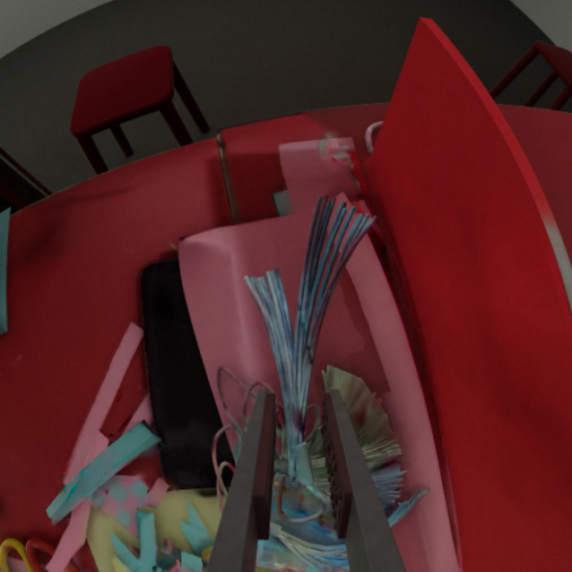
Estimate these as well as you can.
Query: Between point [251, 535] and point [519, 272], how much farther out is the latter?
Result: Approx. 0.046 m.
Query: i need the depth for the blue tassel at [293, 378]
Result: Approx. 0.117 m.
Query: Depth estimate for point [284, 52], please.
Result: Approx. 1.317 m.
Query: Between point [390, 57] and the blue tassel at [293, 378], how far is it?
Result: Approx. 1.736 m.
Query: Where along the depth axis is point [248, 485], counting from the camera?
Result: Approx. 0.069 m.
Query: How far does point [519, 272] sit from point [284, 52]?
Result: Approx. 1.641 m.
